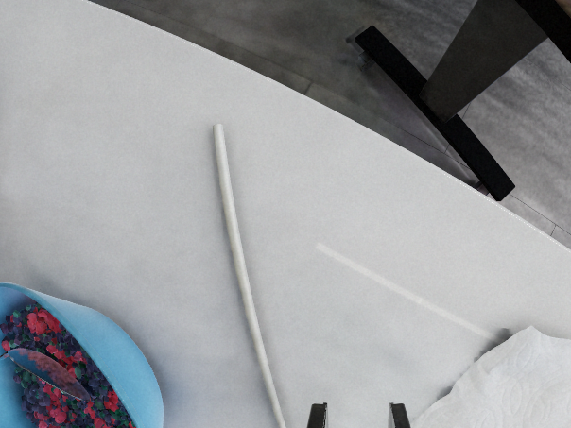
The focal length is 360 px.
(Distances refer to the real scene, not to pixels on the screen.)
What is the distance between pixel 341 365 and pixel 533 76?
3.934 ft

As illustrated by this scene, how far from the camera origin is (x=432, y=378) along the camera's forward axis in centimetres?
18.6

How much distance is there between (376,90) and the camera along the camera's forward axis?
1.016 metres

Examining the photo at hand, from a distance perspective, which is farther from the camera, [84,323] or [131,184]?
[131,184]

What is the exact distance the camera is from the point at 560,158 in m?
0.907

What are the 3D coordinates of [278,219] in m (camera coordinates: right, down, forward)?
(-0.004, 0.003, 0.200)

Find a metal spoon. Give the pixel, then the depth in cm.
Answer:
[56,375], 17.4 cm

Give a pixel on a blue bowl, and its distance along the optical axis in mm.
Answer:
[95,333], 173 mm

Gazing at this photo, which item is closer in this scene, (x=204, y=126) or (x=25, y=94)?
(x=204, y=126)

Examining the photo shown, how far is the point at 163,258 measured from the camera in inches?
8.43

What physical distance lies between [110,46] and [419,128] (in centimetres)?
95.2

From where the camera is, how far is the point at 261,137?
0.656 ft

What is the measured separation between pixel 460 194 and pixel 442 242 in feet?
0.096

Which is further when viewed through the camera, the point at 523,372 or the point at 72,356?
the point at 72,356

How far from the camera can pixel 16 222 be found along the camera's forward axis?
24.1cm

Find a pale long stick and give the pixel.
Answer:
(263, 356)

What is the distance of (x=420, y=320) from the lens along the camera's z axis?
18.7 centimetres

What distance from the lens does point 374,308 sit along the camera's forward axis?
191mm

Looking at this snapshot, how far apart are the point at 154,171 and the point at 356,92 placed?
3.063ft

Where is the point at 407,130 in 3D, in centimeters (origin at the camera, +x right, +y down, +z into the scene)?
(36.4, -25.3, 100.3)
